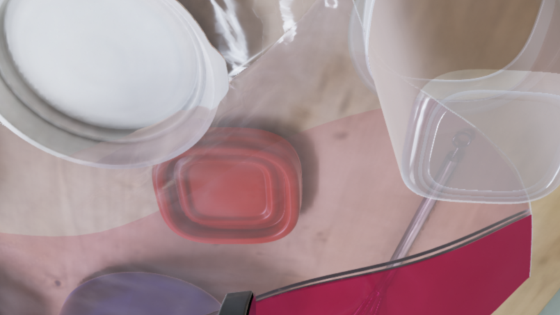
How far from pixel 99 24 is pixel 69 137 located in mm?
56

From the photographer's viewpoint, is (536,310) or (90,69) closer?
(90,69)

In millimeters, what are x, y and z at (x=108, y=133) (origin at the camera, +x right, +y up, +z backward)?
(-74, 10, -269)

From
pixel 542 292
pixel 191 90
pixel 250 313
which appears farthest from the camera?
pixel 542 292

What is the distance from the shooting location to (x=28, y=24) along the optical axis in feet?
0.776

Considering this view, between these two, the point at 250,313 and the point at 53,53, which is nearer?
the point at 250,313

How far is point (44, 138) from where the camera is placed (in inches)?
10.30

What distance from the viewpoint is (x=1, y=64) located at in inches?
9.63

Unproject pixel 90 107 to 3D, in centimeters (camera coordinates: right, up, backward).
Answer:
(-7.9, 2.1, -26.2)

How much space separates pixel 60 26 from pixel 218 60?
0.062 metres

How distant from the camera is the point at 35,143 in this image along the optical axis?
10.24 inches

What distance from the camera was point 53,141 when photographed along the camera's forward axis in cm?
26.3

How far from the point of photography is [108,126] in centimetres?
26.9

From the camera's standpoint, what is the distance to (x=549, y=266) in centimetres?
32.9

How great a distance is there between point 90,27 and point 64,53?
17 millimetres

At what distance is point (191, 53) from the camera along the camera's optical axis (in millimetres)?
242

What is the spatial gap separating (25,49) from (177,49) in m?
0.059
